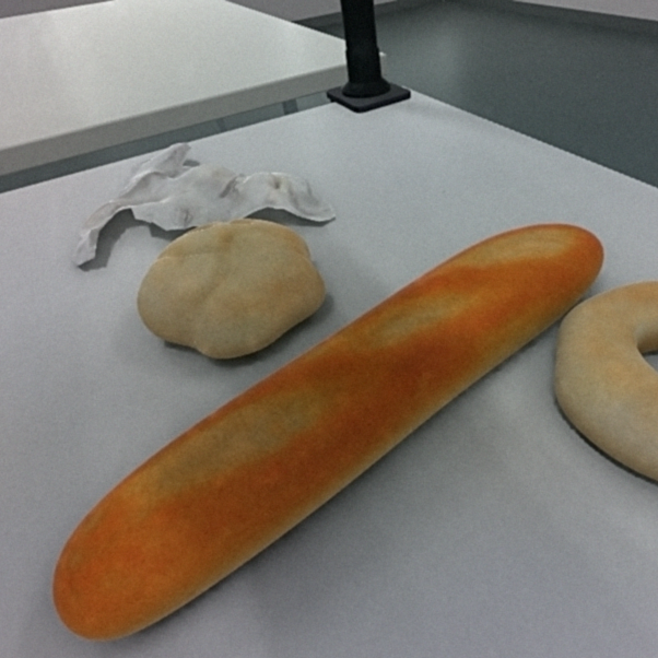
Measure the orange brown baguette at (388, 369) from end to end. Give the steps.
Real size ~ 26.2 cm
Edge pixels: (57, 611), (584, 228)
Apparent size = sqrt((584 - 57)**2 + (611 - 228)**2) = 651 px
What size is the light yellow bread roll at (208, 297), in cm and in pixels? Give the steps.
Real size ~ 9.5 cm
Edge pixels: (147, 328), (308, 248)
Apparent size = sqrt((308 - 147)**2 + (328 - 248)**2) = 180 px
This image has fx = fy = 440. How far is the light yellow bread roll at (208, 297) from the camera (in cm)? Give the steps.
Distance from the camera = focal length * real size / apparent size = 440 * 9.5 / 180 = 23.2 cm
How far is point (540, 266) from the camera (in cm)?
21.2
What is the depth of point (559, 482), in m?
0.17
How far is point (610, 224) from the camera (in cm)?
29.7
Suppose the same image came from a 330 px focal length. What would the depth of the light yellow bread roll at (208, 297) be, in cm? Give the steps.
Distance from the camera = focal length * real size / apparent size = 330 * 9.5 / 180 = 17.4 cm
